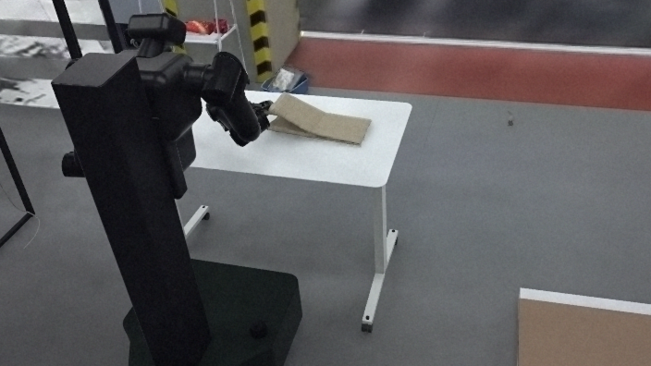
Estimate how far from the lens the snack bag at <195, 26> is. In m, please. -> 4.29 meters.
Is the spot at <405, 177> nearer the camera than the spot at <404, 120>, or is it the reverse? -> The spot at <404, 120>.
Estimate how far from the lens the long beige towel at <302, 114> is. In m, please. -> 2.59 meters.
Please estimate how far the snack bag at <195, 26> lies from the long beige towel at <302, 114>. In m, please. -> 2.02 meters.
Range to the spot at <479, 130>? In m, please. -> 3.96 meters.
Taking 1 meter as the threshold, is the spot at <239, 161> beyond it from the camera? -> Yes.
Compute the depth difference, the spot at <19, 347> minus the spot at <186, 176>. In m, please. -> -0.97 meters.
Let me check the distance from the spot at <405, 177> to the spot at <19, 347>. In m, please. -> 2.09 meters.
